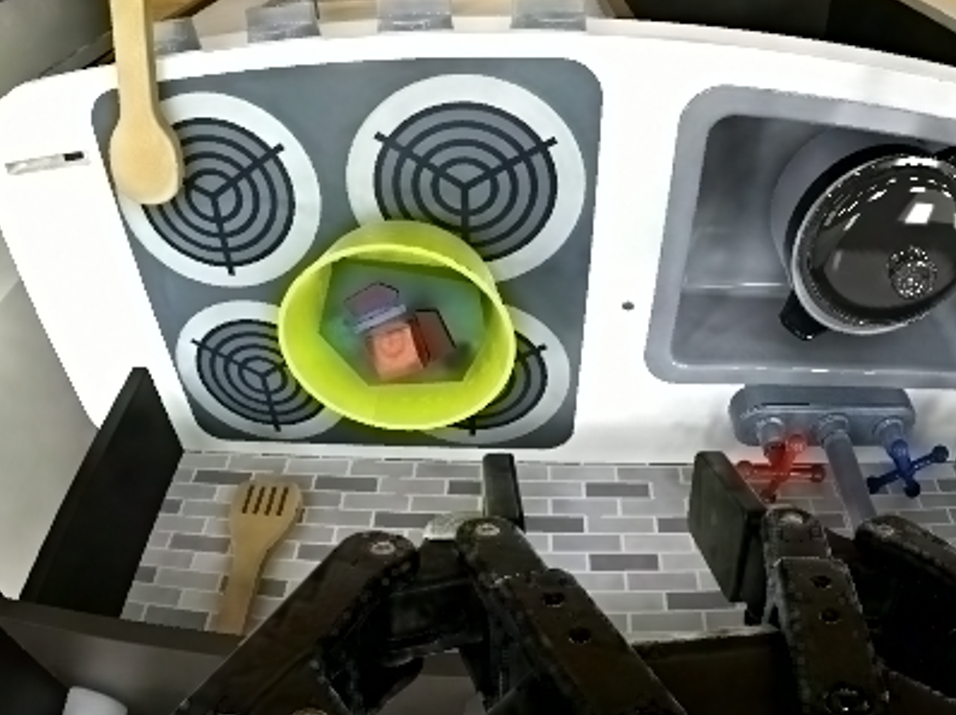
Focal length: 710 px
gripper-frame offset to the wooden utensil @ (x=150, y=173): left: 8 inches; up: 3 inches; forward: 7 inches
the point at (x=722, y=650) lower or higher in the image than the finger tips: lower
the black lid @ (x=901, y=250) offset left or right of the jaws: right: 8 inches
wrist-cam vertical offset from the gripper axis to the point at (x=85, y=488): down: 3 inches
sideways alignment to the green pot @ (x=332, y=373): left: 4 inches
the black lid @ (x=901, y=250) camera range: 13 inches
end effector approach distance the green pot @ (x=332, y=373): 8 inches
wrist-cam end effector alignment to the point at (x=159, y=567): left: 9 inches; down: 6 inches
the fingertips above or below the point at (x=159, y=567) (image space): above
